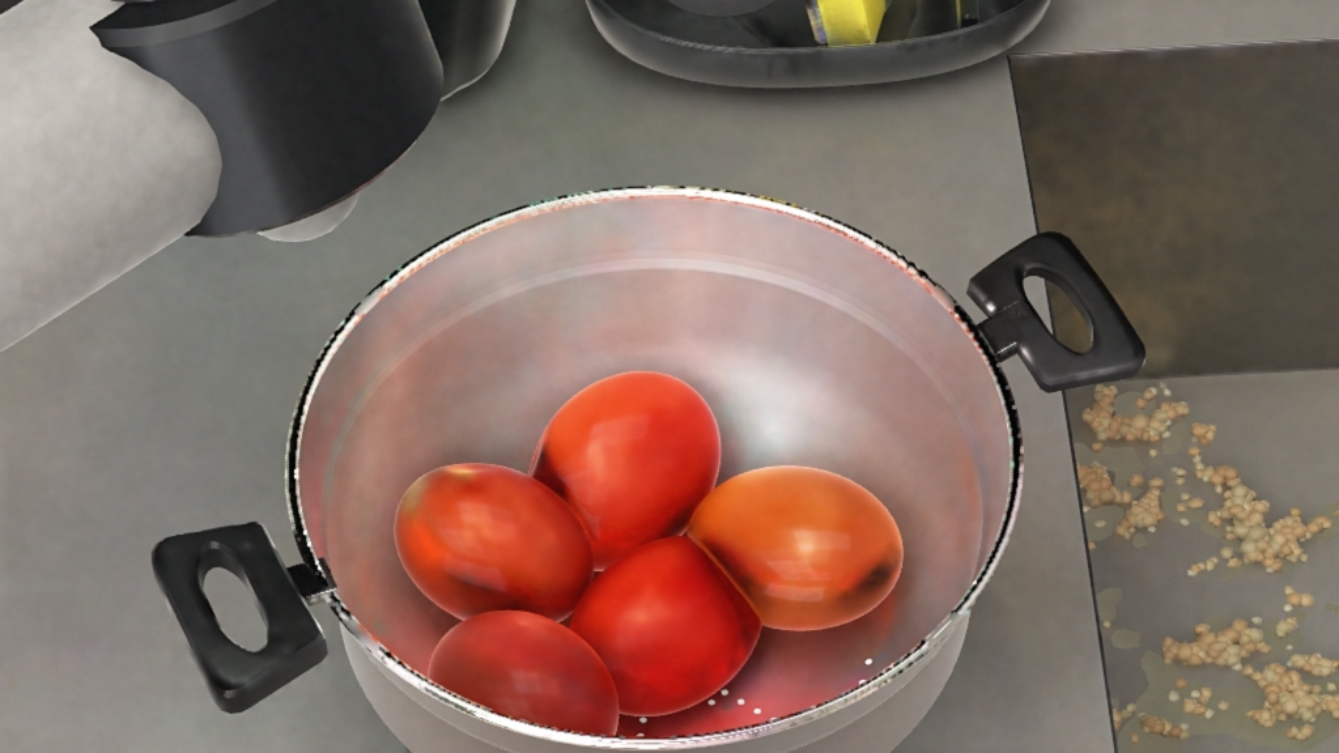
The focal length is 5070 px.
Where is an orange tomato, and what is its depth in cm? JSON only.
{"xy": [804, 541], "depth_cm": 171.5}
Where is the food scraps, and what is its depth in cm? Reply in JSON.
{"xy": [1244, 509], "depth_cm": 207.8}
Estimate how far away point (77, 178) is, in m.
1.17
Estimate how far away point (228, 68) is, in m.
1.18
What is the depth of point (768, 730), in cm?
159.4
